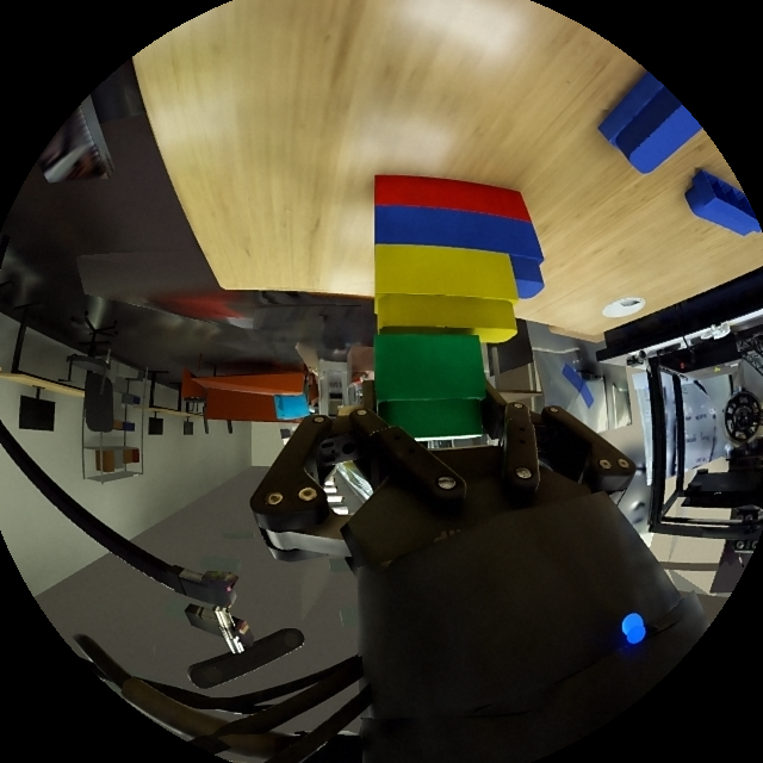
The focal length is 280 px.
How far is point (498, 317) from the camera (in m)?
0.164
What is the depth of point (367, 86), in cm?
10.3
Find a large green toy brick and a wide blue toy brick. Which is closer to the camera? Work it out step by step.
Large green toy brick: pixel (439, 403), depth: about 15.0 cm
Wide blue toy brick: pixel (464, 223), depth: about 17.5 cm
Compare the depths: 15.0 < 17.5
Closer to the camera: large green toy brick
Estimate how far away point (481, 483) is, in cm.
8.2
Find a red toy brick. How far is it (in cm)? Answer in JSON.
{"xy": [395, 194], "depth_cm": 17.8}
